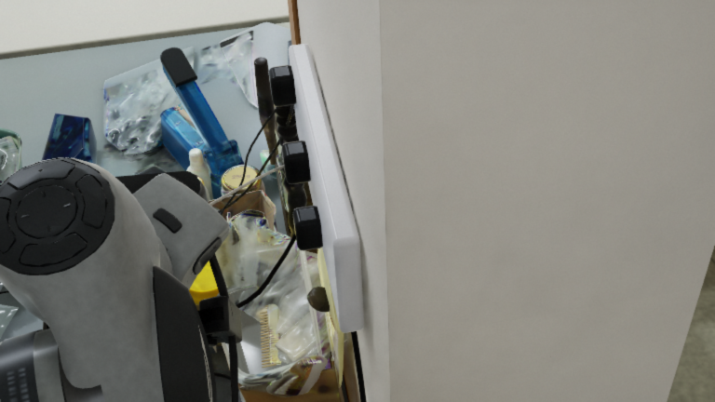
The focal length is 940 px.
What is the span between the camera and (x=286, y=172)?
914 millimetres

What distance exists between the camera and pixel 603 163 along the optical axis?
1.959 feet

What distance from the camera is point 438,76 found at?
1.735 feet

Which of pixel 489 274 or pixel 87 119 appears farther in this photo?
pixel 87 119

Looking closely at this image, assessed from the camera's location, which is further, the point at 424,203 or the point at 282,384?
the point at 282,384

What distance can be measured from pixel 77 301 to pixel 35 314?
64mm

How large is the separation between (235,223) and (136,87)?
743mm

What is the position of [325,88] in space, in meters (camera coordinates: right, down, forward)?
(-0.030, -0.106, 0.880)

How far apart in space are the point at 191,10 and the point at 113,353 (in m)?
1.59

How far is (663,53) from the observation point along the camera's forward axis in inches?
21.52

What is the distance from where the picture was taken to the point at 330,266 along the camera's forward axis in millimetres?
834

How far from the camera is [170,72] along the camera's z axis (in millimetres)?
1493

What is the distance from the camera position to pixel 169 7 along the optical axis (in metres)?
1.99

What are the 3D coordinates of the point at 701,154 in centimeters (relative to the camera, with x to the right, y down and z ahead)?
(22.4, -3.0, 60.8)

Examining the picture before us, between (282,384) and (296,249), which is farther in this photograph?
(296,249)

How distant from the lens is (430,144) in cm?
56.1

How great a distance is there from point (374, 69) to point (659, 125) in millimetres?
185
